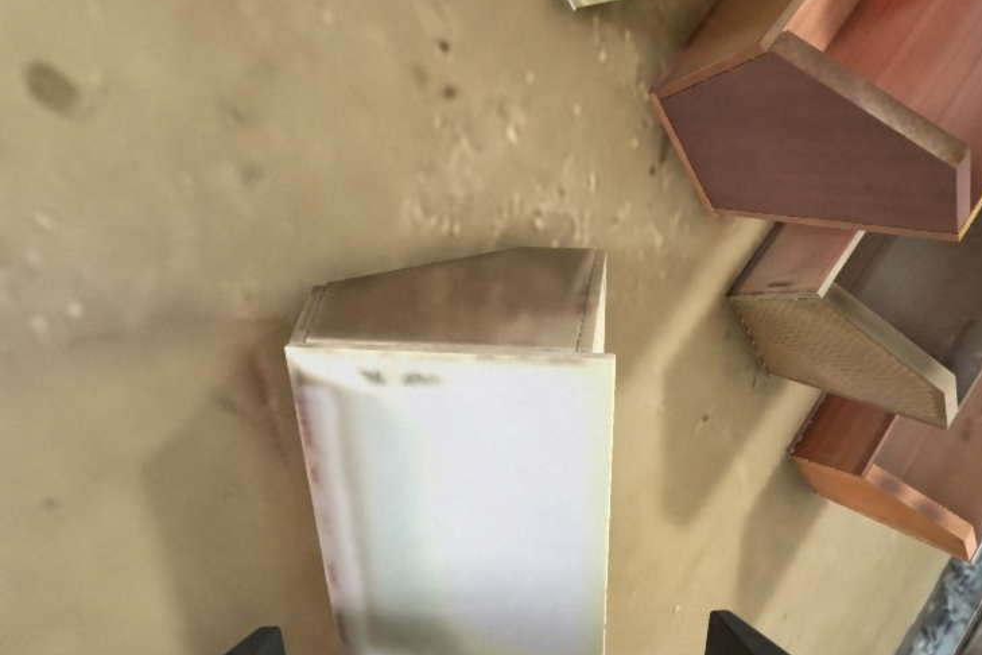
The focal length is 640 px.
sideways and up-down TCP shift to the surface at (x=722, y=255) (centimetres)	7 to the right; 4 up
fingertip-to-surface at (x=763, y=604) lateral offset (centimetres)	12 to the right
jaw tip to the surface at (x=478, y=95) distance (centimetres)	10
